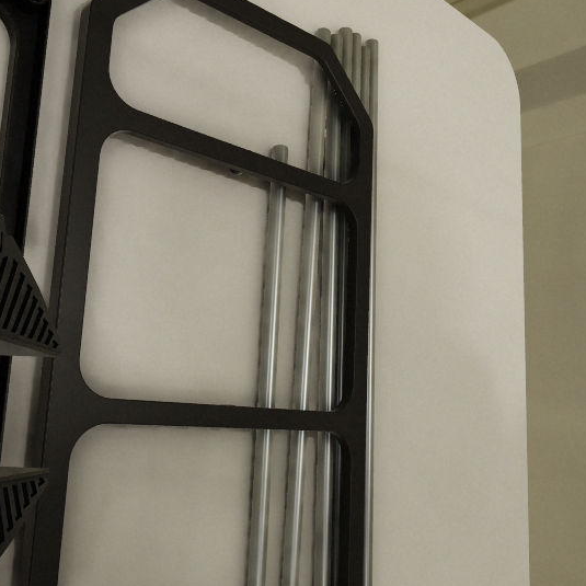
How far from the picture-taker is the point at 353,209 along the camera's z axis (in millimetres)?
406

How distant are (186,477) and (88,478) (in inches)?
2.02

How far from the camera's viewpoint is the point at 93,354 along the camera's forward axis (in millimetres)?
306

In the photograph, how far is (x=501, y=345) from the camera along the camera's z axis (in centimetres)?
54.7

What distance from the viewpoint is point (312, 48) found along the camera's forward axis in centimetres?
39.9

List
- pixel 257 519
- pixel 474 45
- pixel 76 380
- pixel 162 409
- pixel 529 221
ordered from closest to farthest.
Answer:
1. pixel 76 380
2. pixel 162 409
3. pixel 257 519
4. pixel 474 45
5. pixel 529 221

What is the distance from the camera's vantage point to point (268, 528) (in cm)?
36.4

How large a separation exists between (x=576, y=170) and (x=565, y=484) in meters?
0.519

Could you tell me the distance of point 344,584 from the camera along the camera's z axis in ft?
1.222

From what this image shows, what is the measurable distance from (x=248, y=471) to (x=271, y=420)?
3.2cm

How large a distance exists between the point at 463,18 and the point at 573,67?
56.6 centimetres

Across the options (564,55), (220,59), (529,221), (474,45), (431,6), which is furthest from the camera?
(529,221)

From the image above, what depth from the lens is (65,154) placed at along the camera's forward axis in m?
0.307

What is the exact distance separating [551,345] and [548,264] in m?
0.139

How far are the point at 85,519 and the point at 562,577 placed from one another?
1007 millimetres

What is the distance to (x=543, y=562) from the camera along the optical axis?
3.656ft

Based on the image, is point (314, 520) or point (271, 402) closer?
point (271, 402)

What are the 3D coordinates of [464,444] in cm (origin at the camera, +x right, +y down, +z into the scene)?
(12.3, 10.8, 49.8)

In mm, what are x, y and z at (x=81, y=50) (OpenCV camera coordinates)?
(-93, -106, 308)

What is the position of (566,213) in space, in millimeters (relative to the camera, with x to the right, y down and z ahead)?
(462, -135, 1180)

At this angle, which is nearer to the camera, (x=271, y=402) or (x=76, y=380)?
(x=76, y=380)

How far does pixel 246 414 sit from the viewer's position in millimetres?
340

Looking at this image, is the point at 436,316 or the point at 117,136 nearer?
the point at 117,136
